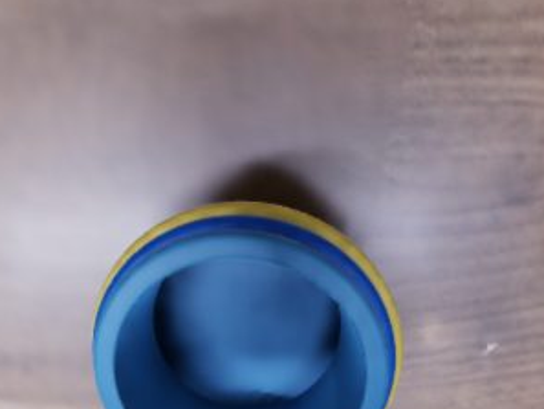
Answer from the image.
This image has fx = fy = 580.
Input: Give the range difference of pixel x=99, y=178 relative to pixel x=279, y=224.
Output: by 5.0cm
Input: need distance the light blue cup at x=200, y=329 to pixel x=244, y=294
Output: Best guess: 1.9cm.
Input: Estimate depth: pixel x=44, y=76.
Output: Roughly 18.6cm.
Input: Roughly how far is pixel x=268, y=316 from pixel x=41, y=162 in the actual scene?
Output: About 9.4cm.
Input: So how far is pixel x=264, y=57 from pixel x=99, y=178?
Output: Best guess: 6.9cm.
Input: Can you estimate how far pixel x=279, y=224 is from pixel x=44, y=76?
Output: Roughly 10.4cm.
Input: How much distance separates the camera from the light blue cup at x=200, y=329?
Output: Roughly 18.2cm from the viewpoint.
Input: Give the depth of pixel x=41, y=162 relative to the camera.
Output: About 19.1cm.
